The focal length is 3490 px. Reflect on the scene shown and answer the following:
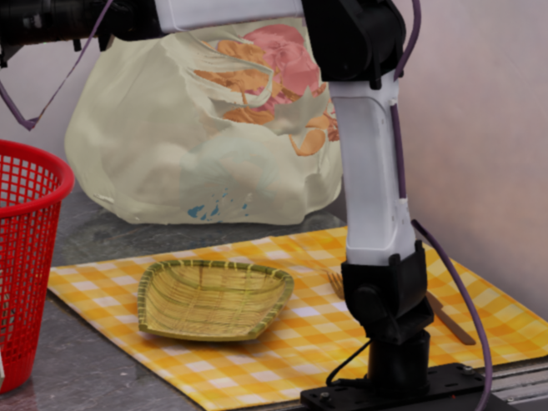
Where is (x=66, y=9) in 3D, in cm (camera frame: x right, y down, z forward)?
(-21.7, -20.5, 364.1)

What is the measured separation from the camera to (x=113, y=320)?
381.3 centimetres

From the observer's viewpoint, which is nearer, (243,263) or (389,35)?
(389,35)

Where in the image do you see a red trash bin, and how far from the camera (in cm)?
(22, 363), 361.8 cm

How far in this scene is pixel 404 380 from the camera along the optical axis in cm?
357.6

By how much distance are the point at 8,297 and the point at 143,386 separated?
0.554 ft

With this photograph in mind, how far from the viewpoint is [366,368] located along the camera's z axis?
3.711 meters

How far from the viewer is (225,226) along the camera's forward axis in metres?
4.139

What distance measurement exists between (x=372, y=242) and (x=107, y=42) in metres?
0.362

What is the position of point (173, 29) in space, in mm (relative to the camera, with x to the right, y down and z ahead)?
(-103, -181, 3587)

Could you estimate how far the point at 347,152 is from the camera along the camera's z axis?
353.7 centimetres

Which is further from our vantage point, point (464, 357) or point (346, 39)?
point (464, 357)

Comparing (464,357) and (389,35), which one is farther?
(464,357)

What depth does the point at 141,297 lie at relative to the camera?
3791mm

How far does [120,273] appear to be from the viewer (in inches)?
155.51

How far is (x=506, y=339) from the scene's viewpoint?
3.807 meters

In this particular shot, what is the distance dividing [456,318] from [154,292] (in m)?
0.336

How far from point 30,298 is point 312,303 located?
427 mm

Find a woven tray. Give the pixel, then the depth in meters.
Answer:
(228, 288), 3.892 meters
